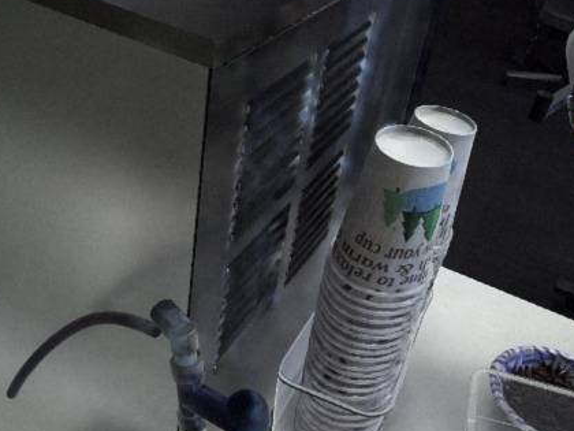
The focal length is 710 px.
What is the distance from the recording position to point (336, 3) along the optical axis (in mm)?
464

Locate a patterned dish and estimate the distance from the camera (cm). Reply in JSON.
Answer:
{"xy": [510, 356], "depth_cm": 79.2}

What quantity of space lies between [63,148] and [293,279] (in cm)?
26.1

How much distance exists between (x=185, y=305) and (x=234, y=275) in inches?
2.43

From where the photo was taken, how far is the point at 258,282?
53.5 cm

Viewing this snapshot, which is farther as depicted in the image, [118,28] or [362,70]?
[362,70]

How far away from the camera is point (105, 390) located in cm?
50.0

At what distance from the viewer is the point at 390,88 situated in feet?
2.261

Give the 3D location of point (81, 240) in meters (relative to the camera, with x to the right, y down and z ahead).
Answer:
(-0.124, 0.015, 0.438)

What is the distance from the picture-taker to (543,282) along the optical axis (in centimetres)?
245.4

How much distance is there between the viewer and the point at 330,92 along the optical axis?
52.4cm

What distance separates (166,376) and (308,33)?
9.29 inches

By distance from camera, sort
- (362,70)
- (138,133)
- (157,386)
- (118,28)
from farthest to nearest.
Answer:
(362,70) > (157,386) > (138,133) > (118,28)

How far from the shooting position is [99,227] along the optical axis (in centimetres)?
42.6

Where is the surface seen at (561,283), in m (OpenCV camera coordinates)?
(0.906, 0.226, 2.298)

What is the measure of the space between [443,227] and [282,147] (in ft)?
0.785

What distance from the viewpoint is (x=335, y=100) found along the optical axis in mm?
544

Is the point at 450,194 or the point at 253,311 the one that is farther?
the point at 450,194
